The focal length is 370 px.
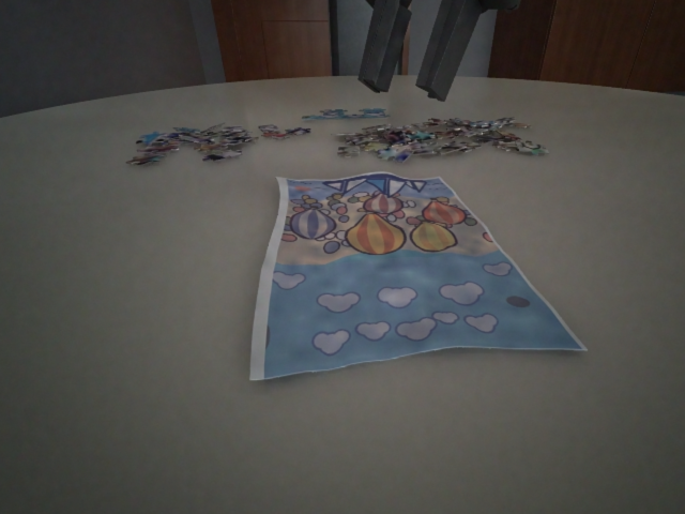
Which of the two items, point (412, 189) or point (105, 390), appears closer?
point (105, 390)

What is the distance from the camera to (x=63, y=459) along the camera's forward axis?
0.08 m

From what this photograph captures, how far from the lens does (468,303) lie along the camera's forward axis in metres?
0.12

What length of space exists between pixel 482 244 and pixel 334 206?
0.07 metres

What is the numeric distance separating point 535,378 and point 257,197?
158 millimetres

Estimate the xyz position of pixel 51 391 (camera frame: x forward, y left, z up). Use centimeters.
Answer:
(10.0, 7.3, -3.4)

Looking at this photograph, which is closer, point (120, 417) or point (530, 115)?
point (120, 417)

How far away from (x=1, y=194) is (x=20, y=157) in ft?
0.25

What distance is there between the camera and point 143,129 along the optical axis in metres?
0.34

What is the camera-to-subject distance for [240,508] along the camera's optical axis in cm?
7.3

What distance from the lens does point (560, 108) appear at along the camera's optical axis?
0.38 m

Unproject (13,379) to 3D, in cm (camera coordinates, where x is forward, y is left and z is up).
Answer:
(10.4, 8.6, -3.2)

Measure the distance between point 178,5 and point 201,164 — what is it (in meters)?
1.97

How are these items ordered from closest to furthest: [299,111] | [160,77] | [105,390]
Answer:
[105,390]
[299,111]
[160,77]

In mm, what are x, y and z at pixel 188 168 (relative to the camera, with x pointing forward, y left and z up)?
(246, 98, 57)

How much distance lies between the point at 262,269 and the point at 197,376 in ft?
0.14

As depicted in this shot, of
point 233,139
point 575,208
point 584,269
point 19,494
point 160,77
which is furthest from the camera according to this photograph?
point 160,77

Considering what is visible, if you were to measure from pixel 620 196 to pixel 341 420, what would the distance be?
7.55 inches

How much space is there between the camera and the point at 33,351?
0.11 meters

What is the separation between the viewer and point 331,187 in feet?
0.65

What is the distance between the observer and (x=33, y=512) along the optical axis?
0.07 meters

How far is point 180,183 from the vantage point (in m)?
0.22

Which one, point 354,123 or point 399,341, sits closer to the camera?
point 399,341
